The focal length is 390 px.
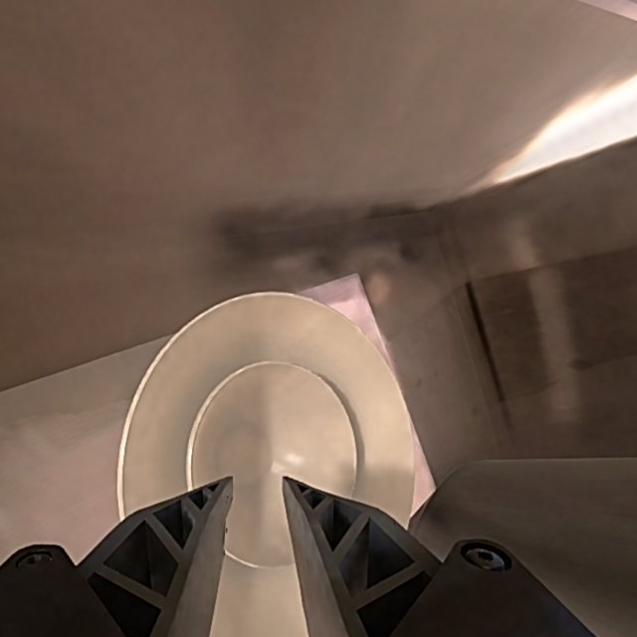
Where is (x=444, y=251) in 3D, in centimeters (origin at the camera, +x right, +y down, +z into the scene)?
(11.5, -6.0, 43.8)

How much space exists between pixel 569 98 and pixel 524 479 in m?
0.255

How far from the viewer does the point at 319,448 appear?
0.222 metres

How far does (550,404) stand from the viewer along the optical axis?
412 mm

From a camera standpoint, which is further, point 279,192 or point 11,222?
point 279,192

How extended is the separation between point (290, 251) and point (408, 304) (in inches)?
5.29

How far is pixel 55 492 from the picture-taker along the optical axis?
155 millimetres

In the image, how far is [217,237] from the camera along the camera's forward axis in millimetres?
259

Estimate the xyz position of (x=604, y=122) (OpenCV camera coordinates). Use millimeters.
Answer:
(197, -134, 356)

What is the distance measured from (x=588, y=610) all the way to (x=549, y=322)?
0.243 metres

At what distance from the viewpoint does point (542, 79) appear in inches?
9.90

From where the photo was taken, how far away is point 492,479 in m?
0.328

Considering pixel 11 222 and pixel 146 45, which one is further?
pixel 11 222

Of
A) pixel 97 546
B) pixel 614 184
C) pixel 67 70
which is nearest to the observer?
pixel 97 546

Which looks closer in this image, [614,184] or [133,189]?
[133,189]

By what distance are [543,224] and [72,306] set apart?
1.260 ft

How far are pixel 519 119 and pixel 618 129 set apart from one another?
0.341 ft

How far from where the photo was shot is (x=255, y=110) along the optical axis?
0.163 meters

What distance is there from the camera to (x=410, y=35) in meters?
0.163

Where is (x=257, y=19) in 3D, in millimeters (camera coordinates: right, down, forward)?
(-21, -83, 123)

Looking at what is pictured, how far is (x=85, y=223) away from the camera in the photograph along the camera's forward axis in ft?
0.608

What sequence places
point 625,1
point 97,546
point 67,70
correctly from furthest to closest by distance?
point 625,1, point 67,70, point 97,546

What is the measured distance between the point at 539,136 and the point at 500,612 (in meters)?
0.381
